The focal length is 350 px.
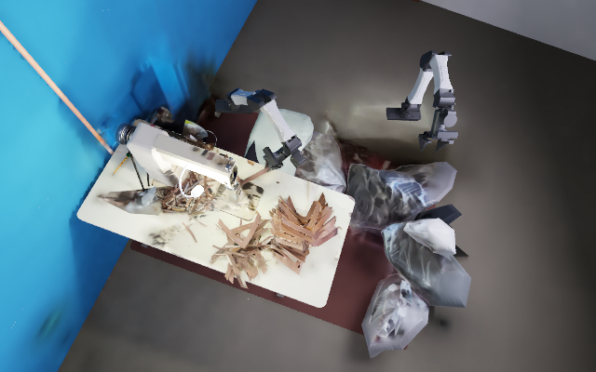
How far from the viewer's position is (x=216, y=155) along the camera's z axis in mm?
1339

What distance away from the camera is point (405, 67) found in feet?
10.077

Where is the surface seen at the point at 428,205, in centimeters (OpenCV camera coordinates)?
(78.6, 11.5, 209.9)

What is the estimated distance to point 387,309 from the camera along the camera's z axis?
6.838ft

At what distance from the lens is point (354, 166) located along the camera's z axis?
8.107 ft

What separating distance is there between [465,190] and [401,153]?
1.824 ft

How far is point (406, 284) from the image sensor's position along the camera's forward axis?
206.7 centimetres

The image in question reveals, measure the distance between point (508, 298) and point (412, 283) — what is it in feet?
2.730

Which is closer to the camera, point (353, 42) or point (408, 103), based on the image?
point (408, 103)

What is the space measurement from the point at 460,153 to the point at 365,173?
0.965m

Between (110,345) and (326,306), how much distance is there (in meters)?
1.328

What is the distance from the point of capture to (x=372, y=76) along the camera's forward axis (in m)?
2.996

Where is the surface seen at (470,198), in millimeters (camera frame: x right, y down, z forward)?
(1326, 97, 2681)

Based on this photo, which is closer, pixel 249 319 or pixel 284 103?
pixel 249 319

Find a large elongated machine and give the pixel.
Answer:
(152, 148)

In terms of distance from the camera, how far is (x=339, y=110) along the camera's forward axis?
9.315ft

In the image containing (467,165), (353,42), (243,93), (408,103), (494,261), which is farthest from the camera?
(353,42)

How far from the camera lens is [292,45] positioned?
302.6 centimetres

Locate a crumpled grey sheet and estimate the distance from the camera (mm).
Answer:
[149, 203], 1636 mm
